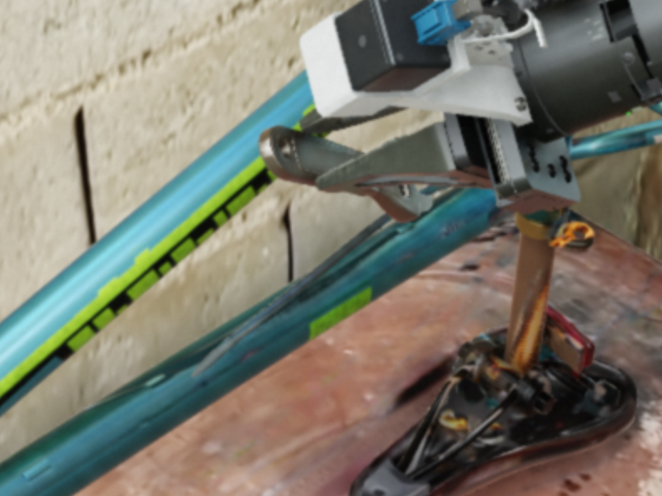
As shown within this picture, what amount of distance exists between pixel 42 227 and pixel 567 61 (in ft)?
2.323

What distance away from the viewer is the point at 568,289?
139.7cm

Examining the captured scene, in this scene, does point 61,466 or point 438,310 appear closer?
point 61,466

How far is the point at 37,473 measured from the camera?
827mm

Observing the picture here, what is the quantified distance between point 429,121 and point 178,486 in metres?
0.500

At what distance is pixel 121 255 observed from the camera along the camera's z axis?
0.797 m

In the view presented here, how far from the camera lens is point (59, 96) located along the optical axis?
1222 mm

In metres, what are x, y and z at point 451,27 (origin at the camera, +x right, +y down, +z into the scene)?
(0.042, -0.076, 0.577)

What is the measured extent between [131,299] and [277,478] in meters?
0.462

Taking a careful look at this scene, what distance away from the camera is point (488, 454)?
121.7cm

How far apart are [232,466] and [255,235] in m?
0.285

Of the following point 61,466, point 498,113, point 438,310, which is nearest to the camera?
point 498,113

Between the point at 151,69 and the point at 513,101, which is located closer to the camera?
the point at 513,101

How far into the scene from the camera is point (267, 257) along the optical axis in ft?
4.919

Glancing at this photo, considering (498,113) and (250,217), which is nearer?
(498,113)

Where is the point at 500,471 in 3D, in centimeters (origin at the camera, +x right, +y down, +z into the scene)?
(12.0, 15.9, 118.9)

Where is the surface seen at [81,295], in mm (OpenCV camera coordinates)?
(-116, 22, 786)

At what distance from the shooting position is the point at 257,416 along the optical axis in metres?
1.286

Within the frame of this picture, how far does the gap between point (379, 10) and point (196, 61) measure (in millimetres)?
739

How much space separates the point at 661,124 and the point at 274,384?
387mm

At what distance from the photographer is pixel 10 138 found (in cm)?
120.8

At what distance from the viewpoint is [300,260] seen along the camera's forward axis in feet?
5.090

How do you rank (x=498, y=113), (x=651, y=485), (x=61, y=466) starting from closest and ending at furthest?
(x=498, y=113) < (x=61, y=466) < (x=651, y=485)
